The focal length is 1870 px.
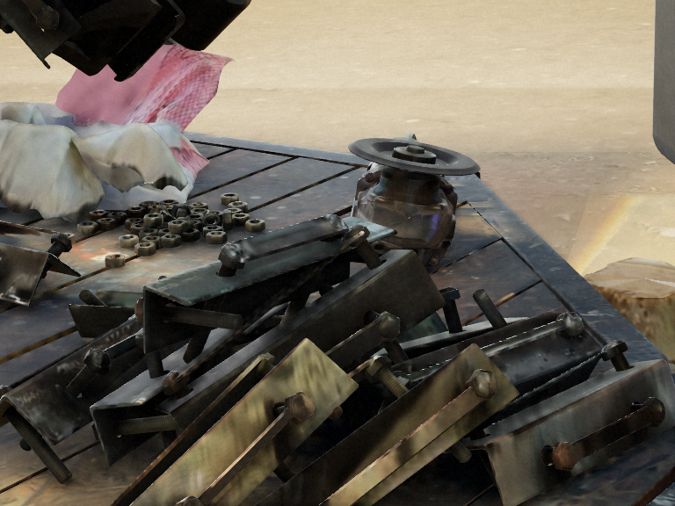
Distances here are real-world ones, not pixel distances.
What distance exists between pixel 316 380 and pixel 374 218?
0.320 meters

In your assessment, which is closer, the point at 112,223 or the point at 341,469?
the point at 341,469

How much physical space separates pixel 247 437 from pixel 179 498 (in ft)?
0.145

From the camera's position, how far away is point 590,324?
112.2 cm

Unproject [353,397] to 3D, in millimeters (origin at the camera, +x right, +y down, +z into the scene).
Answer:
(8, 75, 966)

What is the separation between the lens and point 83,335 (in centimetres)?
111.6

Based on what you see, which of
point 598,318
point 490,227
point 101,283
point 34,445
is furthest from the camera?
point 490,227

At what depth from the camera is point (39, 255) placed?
3.868 ft

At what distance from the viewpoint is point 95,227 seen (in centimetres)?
133.1

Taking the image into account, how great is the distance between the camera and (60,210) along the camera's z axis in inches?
53.19

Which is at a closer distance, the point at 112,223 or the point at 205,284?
the point at 205,284

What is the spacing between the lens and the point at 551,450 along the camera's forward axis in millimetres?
894

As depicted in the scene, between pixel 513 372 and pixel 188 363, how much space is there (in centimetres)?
16.5

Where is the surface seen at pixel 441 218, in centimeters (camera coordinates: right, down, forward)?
(6.6, -2.2, 117.8)

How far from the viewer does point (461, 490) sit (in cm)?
90.0

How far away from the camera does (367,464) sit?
0.848 metres

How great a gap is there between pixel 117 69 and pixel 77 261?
0.133 m
